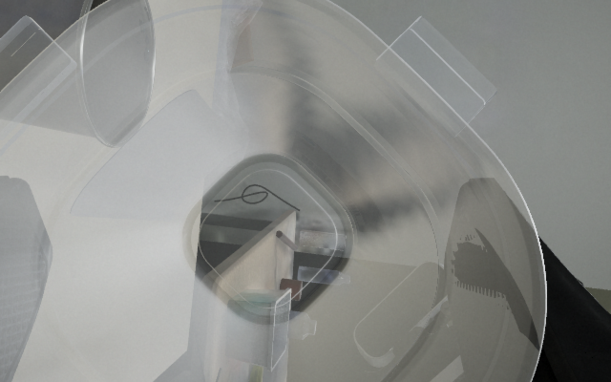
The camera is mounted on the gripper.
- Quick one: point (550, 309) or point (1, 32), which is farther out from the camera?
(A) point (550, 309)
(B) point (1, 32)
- (B)
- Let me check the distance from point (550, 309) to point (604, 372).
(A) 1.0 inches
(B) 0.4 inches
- (B)
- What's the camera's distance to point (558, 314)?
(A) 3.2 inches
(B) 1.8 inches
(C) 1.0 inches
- (A)
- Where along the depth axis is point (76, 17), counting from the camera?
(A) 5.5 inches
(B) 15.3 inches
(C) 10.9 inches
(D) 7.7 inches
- (C)
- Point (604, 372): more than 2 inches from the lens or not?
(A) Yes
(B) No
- (A)
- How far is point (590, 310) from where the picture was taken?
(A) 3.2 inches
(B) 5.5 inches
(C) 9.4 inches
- (A)
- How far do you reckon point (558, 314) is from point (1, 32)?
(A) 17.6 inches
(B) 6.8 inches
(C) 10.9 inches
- (C)
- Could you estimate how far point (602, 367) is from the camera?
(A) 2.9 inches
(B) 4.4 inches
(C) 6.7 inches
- (A)
